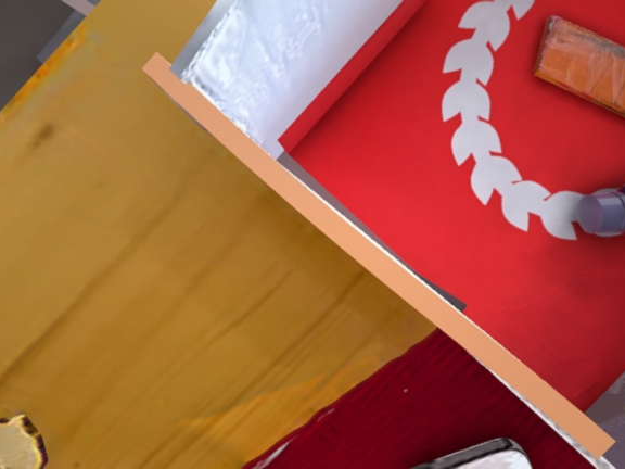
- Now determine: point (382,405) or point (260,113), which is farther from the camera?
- I'd go with point (382,405).
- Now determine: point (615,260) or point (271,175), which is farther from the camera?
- I'd go with point (615,260).
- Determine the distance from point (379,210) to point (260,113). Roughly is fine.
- The distance is about 9 centimetres.
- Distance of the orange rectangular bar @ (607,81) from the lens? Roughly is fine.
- It's roughly 17 centimetres from the lens.
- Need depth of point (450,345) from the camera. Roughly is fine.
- The camera is 19 centimetres from point (450,345).
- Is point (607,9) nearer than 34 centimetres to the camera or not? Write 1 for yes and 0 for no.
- 1
